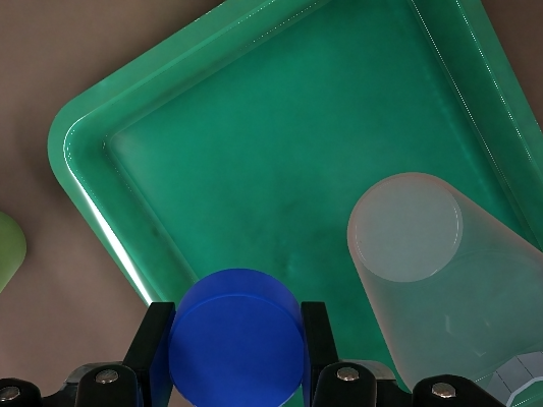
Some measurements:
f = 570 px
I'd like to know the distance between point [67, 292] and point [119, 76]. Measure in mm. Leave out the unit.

160

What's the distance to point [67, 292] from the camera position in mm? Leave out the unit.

395

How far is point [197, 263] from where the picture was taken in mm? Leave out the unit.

387

